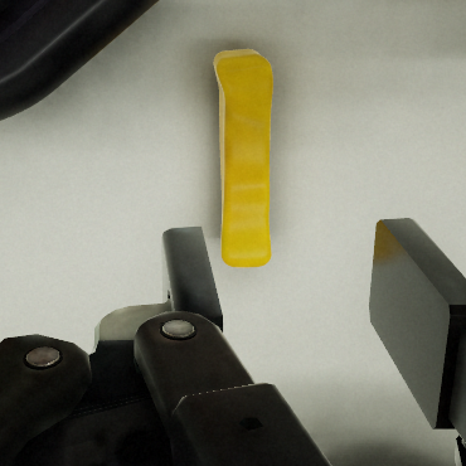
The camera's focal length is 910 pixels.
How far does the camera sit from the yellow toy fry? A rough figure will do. 20 centimeters
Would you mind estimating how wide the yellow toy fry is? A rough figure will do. 1 centimeter
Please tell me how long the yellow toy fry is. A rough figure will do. 5 centimeters
